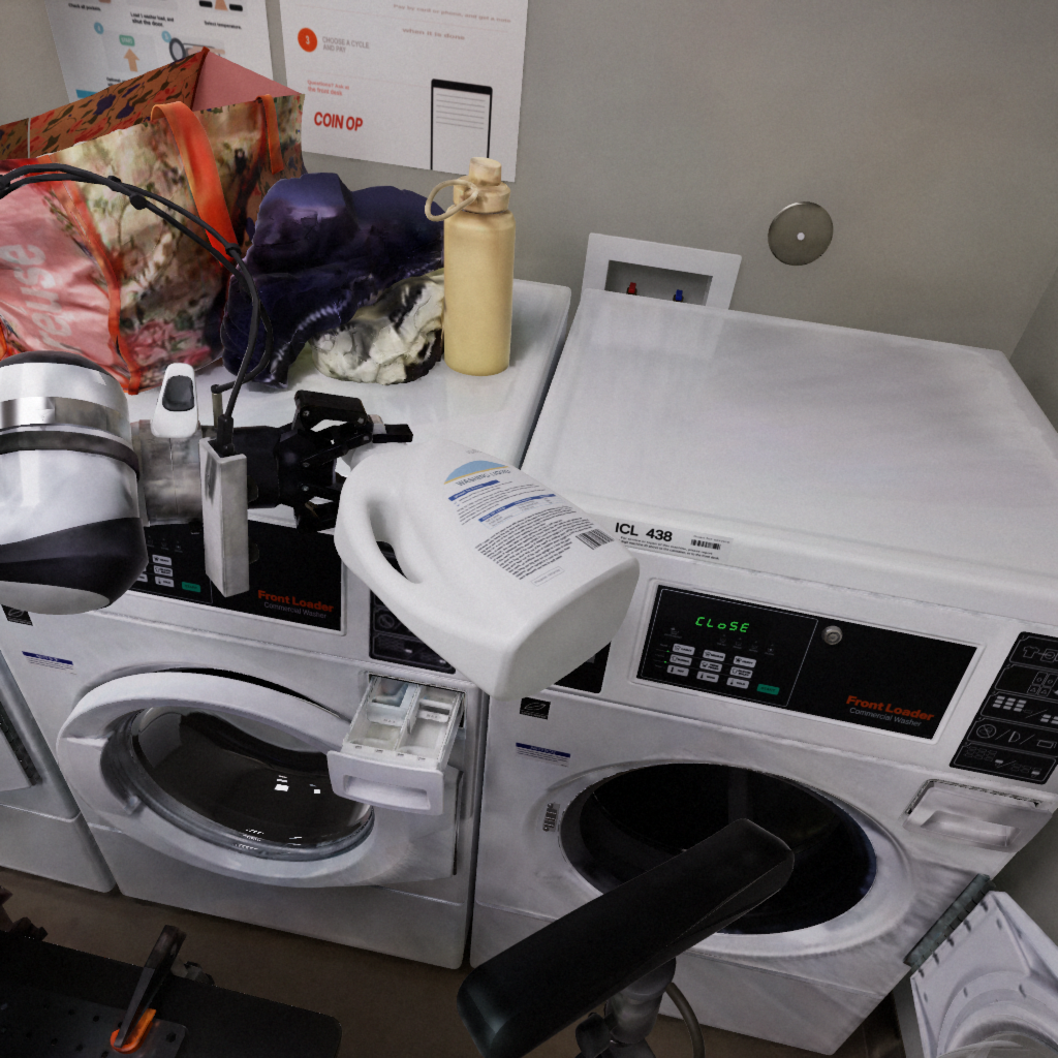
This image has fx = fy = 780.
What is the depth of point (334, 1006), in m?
1.462
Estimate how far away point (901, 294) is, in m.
1.375
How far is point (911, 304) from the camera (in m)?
1.381
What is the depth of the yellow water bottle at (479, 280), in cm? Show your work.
Physical size ≈ 20.7 cm
Opposite edges: (479, 214), (479, 375)
Apparent size = 375 - 214 = 161 px
Distance from the camera = focal length · physical size / apparent size = 780 · 20.7 / 161 = 100.3 cm
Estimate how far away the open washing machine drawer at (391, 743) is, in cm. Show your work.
Physical size ≈ 12.9 cm
Opposite edges: (346, 735), (449, 755)
Apparent size = √((449 - 346)² + (755 - 735)²) = 105 px
Distance from the camera = focal length · physical size / apparent size = 780 · 12.9 / 105 = 95.8 cm
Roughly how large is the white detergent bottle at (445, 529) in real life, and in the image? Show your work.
Physical size ≈ 26.2 cm
Opposite edges: (353, 456), (597, 651)
Apparent size = √((597 - 353)² + (651 - 456)²) = 312 px
